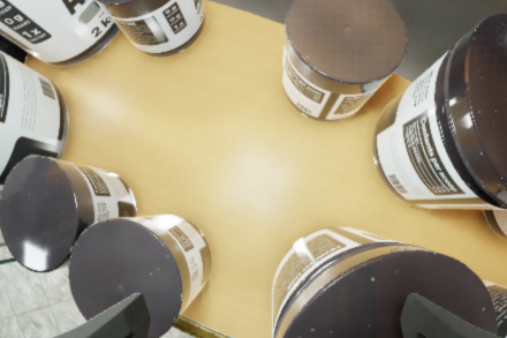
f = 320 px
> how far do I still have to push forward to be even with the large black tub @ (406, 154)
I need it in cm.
14 cm
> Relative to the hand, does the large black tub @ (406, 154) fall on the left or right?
right
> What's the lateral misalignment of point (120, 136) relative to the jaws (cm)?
17 cm left
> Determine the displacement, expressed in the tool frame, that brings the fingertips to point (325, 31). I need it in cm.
4 cm right / 10 cm up / 15 cm forward
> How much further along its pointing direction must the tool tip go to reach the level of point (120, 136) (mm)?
231 mm
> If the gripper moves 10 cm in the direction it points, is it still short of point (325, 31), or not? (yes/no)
yes
